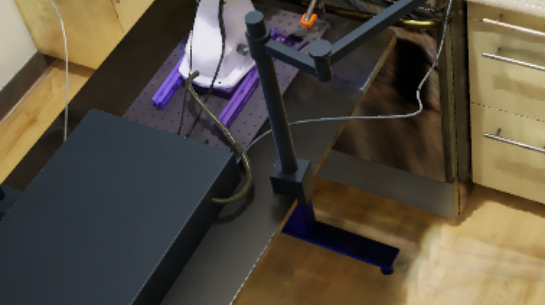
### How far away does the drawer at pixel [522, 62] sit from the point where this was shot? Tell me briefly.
Its depth is about 2.50 metres.

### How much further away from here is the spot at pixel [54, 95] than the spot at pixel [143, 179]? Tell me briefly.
Estimated 1.60 metres.

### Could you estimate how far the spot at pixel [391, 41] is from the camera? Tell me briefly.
Somewhere near 2.35 metres.

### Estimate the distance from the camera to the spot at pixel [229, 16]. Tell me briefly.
I'd say 2.23 metres.

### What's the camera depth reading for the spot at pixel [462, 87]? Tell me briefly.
I'd estimate 2.69 metres.

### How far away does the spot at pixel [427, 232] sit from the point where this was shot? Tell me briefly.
It's about 3.04 metres away.

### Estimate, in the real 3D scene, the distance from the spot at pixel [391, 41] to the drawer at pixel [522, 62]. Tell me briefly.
approx 0.37 metres

